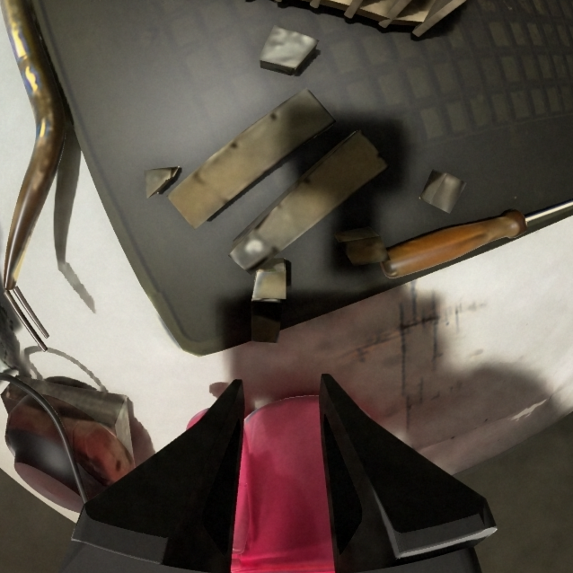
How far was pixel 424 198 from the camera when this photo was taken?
12.2 centimetres

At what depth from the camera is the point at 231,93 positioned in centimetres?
10.7

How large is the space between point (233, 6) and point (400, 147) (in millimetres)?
94

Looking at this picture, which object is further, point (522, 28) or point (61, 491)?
point (61, 491)

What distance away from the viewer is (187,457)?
0.193 feet

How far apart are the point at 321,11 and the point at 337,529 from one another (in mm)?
187

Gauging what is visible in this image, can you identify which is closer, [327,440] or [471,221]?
[327,440]

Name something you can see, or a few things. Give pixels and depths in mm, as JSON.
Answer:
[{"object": "brown handled screwdriver", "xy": [422, 247], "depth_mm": 125}, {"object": "dark maroon rounded container", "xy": [67, 425], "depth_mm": 141}, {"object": "bent metal rod", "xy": [45, 88], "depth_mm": 87}, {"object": "block", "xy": [271, 318], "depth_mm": 140}]

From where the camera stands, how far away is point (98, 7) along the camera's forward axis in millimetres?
80

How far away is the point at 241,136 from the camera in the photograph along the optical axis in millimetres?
100

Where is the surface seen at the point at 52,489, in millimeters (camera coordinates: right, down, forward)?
(-153, 133, 130)

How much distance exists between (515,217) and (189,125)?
15.6 centimetres

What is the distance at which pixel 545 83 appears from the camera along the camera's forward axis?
3.81 inches

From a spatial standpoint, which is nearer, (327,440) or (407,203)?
(327,440)

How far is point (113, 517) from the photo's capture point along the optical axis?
0.121ft

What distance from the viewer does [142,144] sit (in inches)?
4.46

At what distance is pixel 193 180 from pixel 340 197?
2.17 inches

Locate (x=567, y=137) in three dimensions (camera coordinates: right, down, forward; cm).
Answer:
(15.8, -8.4, 10.9)
